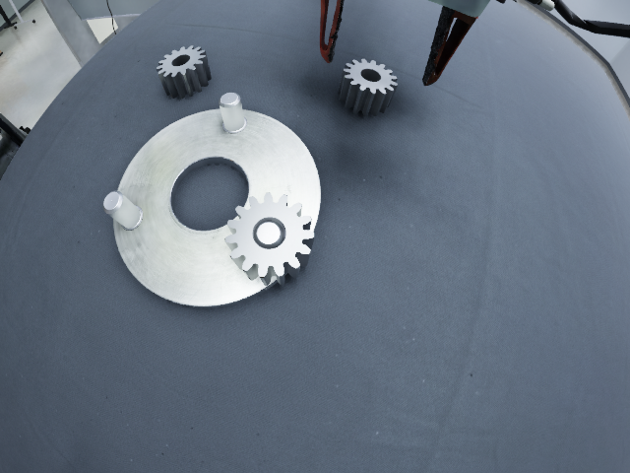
Operator: Is the separation between the silver planetary gear seen at x=365, y=82 and the camera under 390 millimetres?
[A] No
[B] Yes
Robot: B
Operator: Report the point-to-point distance between the spot at pixel x=180, y=159 and the silver planetary gear seen at x=365, y=82.
[A] 139 millimetres
[B] 55 millimetres
[C] 221 millimetres
[D] 87 millimetres
Robot: A
Operator: Camera distance of the spot at pixel x=587, y=144?
[A] 430 millimetres
[B] 242 millimetres
Robot: B
